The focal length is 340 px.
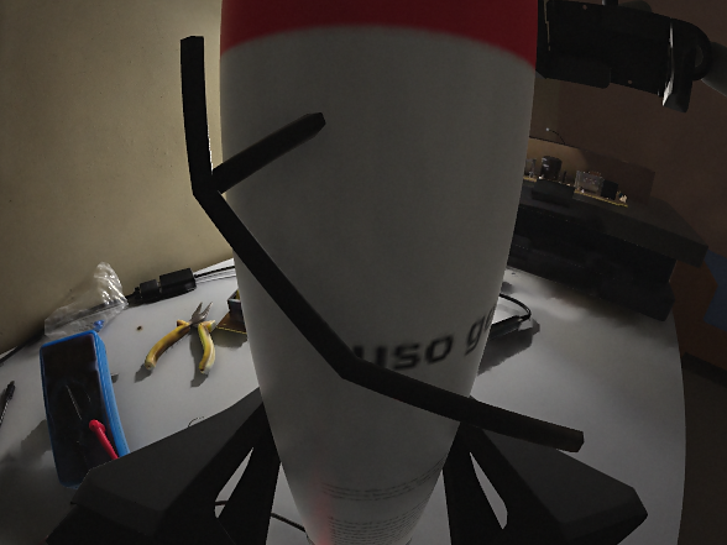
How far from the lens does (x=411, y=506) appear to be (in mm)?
78

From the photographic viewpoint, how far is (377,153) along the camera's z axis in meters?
0.03

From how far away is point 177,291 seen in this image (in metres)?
0.42

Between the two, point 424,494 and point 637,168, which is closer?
point 424,494

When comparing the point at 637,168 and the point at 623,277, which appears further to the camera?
the point at 637,168

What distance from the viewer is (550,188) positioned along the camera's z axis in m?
0.42

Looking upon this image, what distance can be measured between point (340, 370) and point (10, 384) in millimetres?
456

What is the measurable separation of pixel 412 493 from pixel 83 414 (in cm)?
25.6

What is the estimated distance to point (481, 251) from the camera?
43 mm

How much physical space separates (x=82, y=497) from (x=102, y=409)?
0.23 metres

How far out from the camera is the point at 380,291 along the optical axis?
0.134 ft

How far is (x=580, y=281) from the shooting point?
455 millimetres

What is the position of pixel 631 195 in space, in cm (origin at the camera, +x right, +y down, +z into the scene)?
(48.7, -13.8, 46.8)

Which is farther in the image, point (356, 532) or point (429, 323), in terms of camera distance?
point (356, 532)

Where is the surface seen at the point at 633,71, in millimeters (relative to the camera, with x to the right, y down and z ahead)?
(209, -156, 168)

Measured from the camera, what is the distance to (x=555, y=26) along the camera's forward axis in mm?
189

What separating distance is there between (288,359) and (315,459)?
0.092 ft
